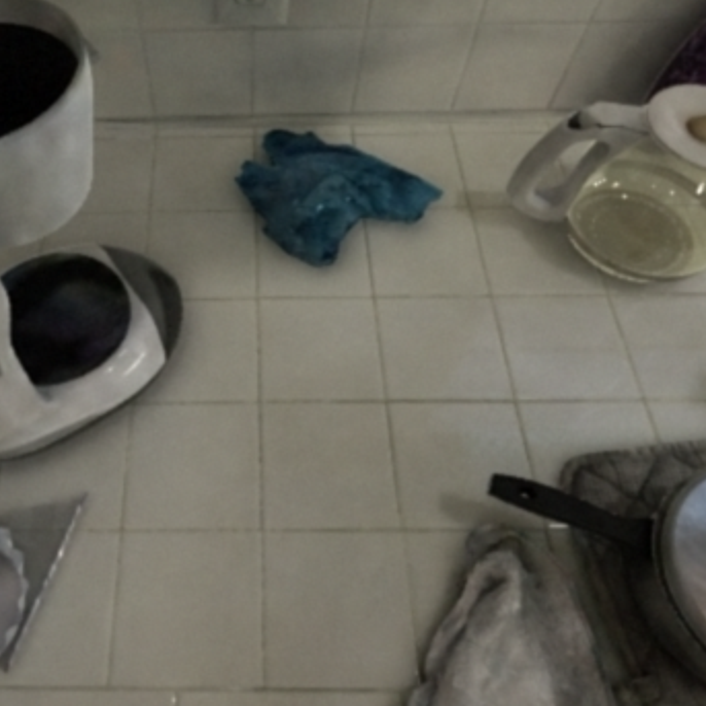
Comparing the grey cloth near (540, 672) with the glass coffee carafe near (659, 180), the object at greater depth is the glass coffee carafe.
The distance between the lens and the grey quilted pot holder near (669, 692) is fifty-one centimetres.
The point at (180, 363) appears at a camera distance of fifty-nine centimetres.
The picture puts the point at (225, 210) at a depth of sixty-eight centimetres.
